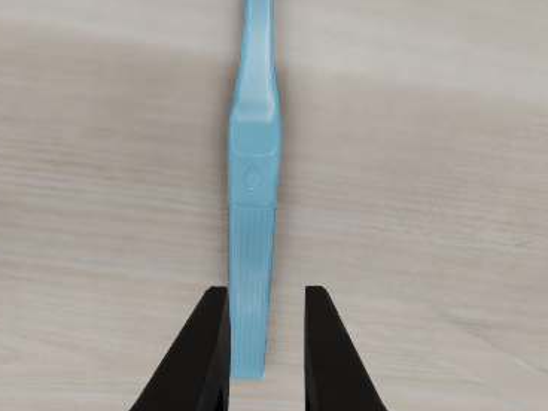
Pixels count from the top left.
the point at [88, 73] lateral offset relative to the gripper (centimeters; count right as positive) ... -4.1
approach-axis distance from the fingertips to the blue toothbrush (centimeters) ... 5.1
the blue toothbrush lateral position vs fingertips (centimeters; use signs: + is right) ... -0.5
left or right from the jaws to the point at [426, 115] ... right
fingertip plane to the point at [88, 73] (centimeters) ... 5.6
gripper approach offset of the point at [426, 115] (centimeters) ... 5.7
